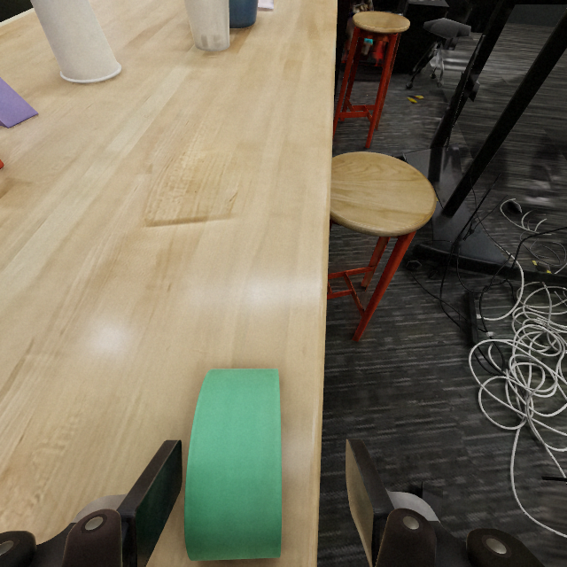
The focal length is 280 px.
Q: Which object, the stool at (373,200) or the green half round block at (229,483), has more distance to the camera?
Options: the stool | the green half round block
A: the stool
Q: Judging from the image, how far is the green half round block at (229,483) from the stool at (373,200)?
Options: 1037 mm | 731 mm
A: 731 mm
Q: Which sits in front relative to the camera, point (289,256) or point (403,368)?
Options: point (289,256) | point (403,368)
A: point (289,256)
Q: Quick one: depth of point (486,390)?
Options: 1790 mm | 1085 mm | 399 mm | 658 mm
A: 1085 mm
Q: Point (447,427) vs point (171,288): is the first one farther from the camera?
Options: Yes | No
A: Yes
